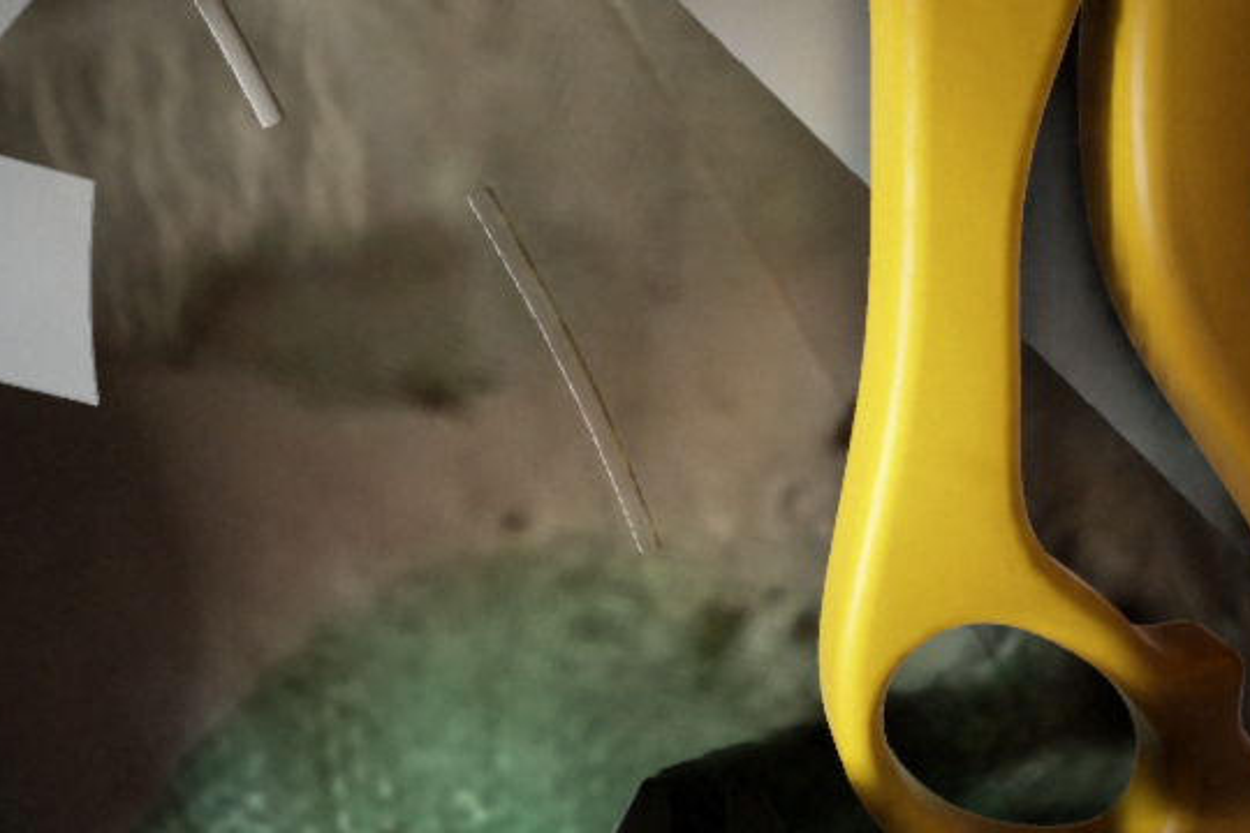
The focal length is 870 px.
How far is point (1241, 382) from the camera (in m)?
0.069
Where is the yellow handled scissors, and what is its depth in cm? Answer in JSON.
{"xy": [924, 563], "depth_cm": 7.1}
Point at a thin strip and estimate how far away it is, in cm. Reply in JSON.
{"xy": [596, 417], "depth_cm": 8.2}
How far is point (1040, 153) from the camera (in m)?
0.074
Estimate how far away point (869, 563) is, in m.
0.071
